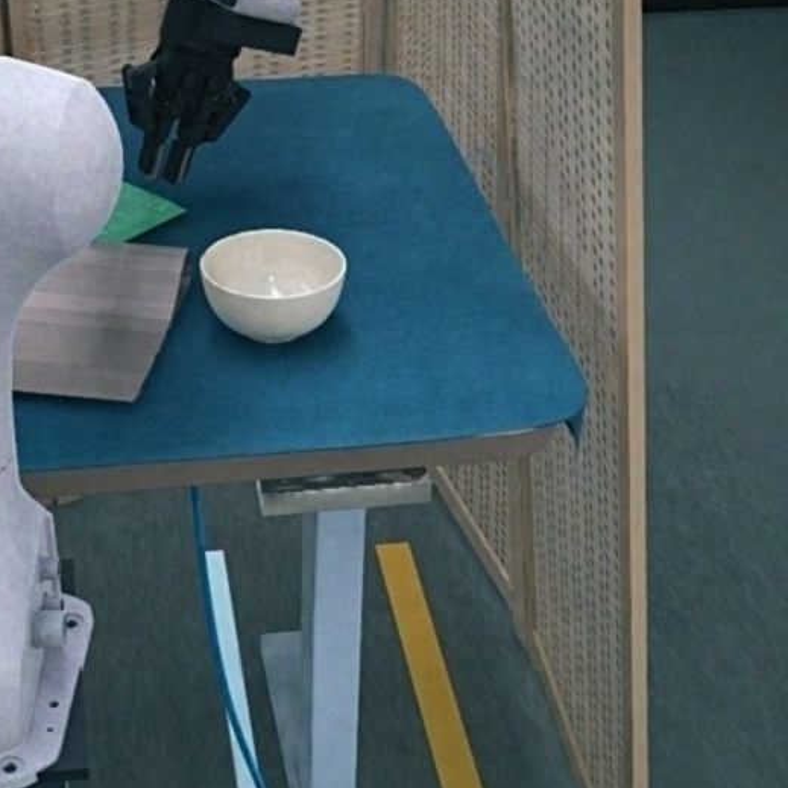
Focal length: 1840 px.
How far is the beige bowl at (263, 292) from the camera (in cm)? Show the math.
Actual size: about 11.0 cm
Opposite edges: (203, 286), (343, 286)
Apparent size = 343 - 203 = 140 px
Distance from the camera = focal length * actual size / apparent size = 1840 * 11.0 / 140 = 144.6 cm
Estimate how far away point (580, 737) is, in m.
2.037
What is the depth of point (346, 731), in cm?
193.2
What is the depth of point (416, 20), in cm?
229.8
